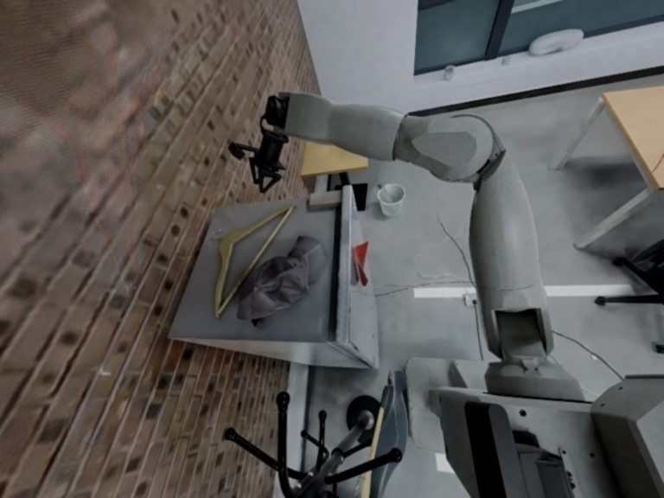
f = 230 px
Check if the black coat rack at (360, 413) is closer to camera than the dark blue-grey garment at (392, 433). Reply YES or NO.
NO.
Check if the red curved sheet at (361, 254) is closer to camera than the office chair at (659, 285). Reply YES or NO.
YES.
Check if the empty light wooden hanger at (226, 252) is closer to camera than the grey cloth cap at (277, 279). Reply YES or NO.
NO.
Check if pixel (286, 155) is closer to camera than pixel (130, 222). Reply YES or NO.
NO.
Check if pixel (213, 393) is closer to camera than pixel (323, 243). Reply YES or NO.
NO.
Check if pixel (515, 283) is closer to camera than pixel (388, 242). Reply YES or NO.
YES.
